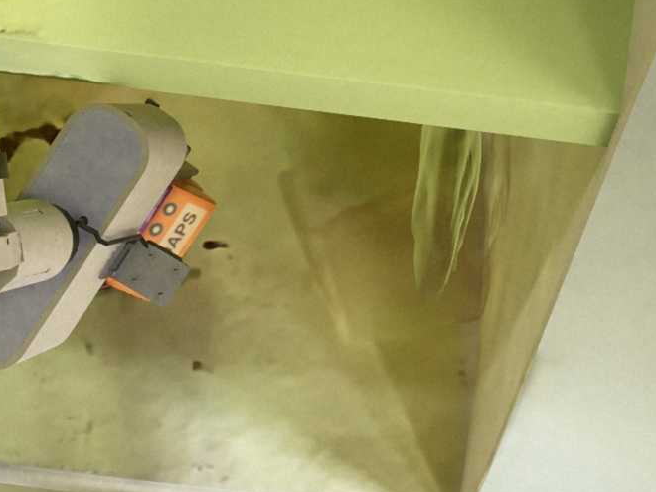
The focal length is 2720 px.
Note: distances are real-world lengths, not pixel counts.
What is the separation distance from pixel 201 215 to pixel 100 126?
0.17m

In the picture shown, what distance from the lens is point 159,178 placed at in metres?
1.43

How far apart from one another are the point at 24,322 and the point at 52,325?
2.4 cm

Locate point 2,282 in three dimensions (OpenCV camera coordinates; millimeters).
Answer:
(-155, 18, 1295)

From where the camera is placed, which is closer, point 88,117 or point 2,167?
point 2,167

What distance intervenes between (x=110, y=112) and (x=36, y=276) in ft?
0.33

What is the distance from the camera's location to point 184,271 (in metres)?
1.47

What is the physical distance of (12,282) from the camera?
1298 mm

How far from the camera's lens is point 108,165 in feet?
4.54

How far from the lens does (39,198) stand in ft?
4.57

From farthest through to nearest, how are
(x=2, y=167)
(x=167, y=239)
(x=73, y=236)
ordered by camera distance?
(x=167, y=239) > (x=73, y=236) > (x=2, y=167)

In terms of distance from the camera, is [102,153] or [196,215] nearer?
[102,153]

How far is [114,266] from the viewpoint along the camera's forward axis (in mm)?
1453

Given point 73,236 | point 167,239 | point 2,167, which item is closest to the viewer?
point 2,167

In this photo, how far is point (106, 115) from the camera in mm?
1383

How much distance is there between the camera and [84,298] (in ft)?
4.77

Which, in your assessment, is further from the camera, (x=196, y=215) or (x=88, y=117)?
(x=196, y=215)

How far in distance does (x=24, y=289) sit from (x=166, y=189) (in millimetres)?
148

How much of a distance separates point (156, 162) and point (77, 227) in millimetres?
53

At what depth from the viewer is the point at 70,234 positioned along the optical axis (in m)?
1.37

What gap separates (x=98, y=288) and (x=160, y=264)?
1.48 inches

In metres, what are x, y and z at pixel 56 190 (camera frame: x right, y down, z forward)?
(-0.139, -0.028, 1.391)

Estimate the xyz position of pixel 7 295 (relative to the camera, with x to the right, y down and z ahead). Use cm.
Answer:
(-16.5, 2.6, 140.1)
